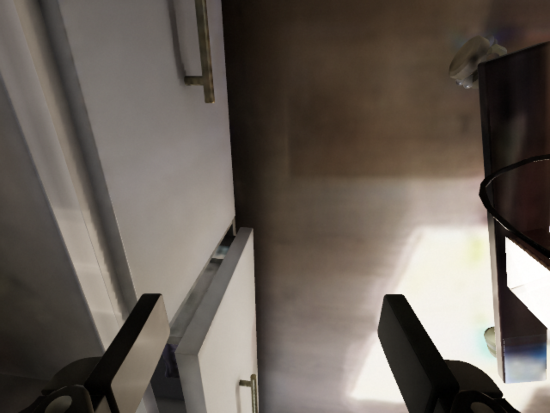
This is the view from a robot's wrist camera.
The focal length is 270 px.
Operator: is point (229, 212) closer than 70 centimeters to the camera
A: Yes
B: No
Robot: A
Operator: How far does point (210, 196) lie from the point of view of this shot?
A: 17.4 centimeters
B: 24.4 centimeters
C: 12.4 centimeters
D: 34.2 centimeters
Robot: D
Operator: At what distance from the camera does point (20, 56) appear?
A: 27.1 centimeters
B: 12.2 centimeters
C: 18.2 centimeters
D: 40.4 centimeters
Robot: B
Operator: What's the depth to point (191, 12)?
A: 13.3 centimeters
B: 26.5 centimeters
C: 52.8 centimeters
Robot: B
Operator: By what amount is point (506, 292) deeper than point (490, 119)?
A: 4.6 centimeters
B: 21.9 centimeters
C: 10.1 centimeters
Robot: C
Operator: Can you tell how far point (89, 403) is from the camera?
A: 14.3 centimeters
B: 6.6 centimeters
C: 1.4 centimeters
D: 3.1 centimeters
Robot: B
Operator: need distance point (490, 119) to point (506, 292)
A: 49.2 centimeters
B: 78.7 centimeters
C: 30.8 centimeters
D: 19.2 centimeters
Robot: C
Operator: Between point (210, 196) and point (89, 403), what's the distance?
A: 57.8 centimeters
B: 28.5 centimeters
C: 14.0 centimeters
Robot: B
